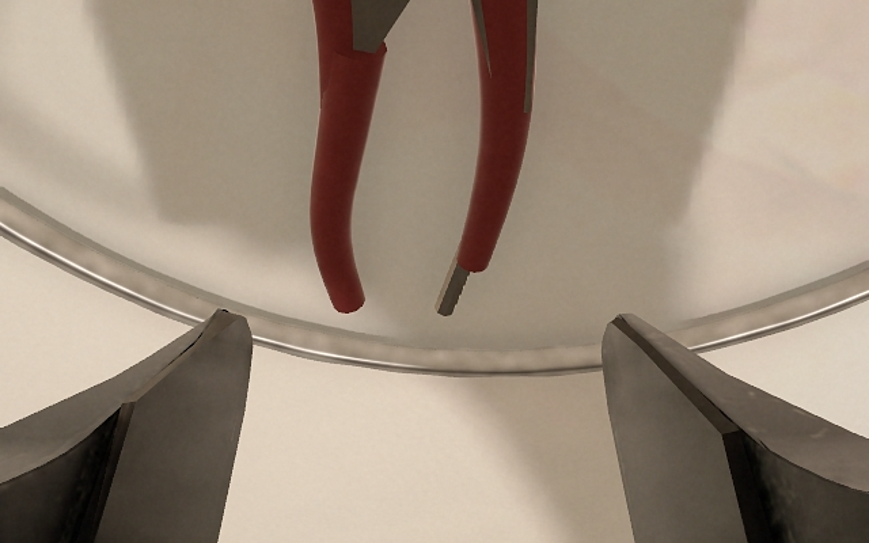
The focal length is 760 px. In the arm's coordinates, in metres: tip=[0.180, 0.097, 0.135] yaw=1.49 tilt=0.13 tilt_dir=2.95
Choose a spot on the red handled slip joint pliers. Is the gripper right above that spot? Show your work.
Red handled slip joint pliers: pixel (340, 73)
Going straight down, the gripper lands at: (420, 142)
Gap right in the picture ≈ -0.016 m
Gap up in the picture ≈ 0.026 m
Picture right, in the arm's axes = (cos(yaw), sin(yaw)) = (cos(1.49), sin(1.49)) = (0.081, 0.997)
Picture up, in the arm's axes = (-sin(yaw), cos(yaw)) = (-0.997, 0.081)
Move = gap right · picture right + gap up · picture up = -0.016 · (0.081, 0.997) + 0.026 · (-0.997, 0.081) = (-0.027, -0.014) m
Target = tip + move = (0.180, 0.097) + (-0.027, -0.014) = (0.153, 0.083) m
Length of the move = √((-0.027)² + (-0.014)²) = 0.030 m
Lined up (within 0.02 m)? 0.030 ≥ 0.02, so no
